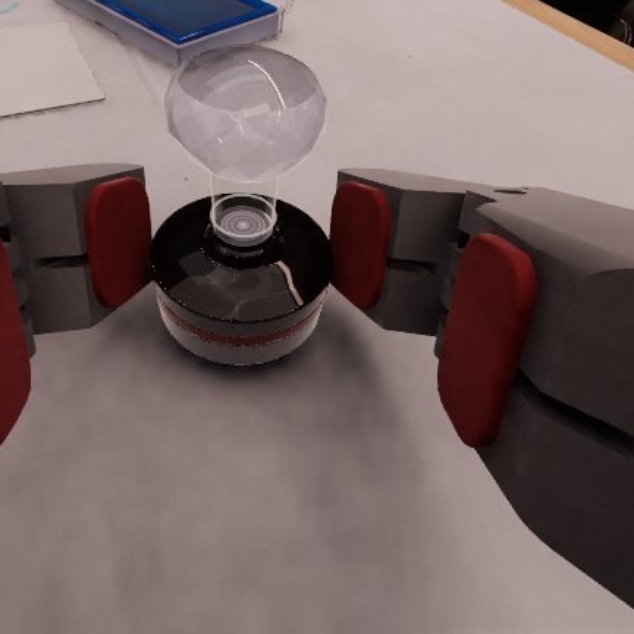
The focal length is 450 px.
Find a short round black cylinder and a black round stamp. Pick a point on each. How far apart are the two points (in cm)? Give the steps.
Short round black cylinder: at (266, 350), depth ≈ 12.6 cm
Black round stamp: at (237, 118), depth ≈ 8.3 cm
Difference in the image plane ≈ 4.6 cm
Depth difference = 12.6 - 8.3 = 4.3 cm
Total distance = √(difference in the image plane² + depth difference²) = √(4.6² + 4.3²) = 6.3 cm
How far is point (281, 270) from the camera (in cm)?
12.2
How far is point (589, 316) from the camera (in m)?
0.048
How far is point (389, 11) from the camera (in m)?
0.340
